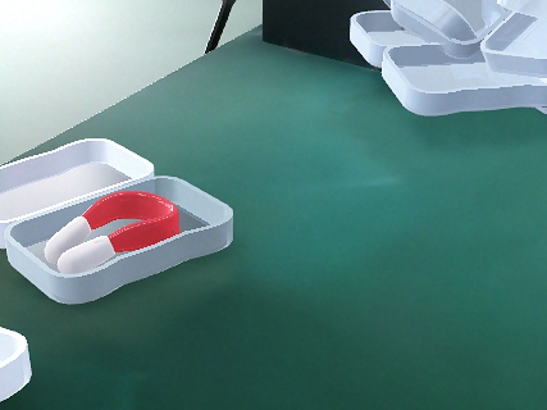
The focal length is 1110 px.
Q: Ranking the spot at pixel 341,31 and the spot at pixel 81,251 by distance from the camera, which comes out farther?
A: spot at pixel 341,31
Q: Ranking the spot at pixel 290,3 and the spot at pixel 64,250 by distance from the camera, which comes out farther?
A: spot at pixel 290,3
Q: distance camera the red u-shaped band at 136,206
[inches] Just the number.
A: 12.5
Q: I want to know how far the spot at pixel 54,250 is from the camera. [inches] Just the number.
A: 11.8
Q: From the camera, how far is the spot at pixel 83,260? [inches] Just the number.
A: 11.6
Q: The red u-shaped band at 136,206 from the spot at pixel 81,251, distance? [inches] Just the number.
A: 1.2
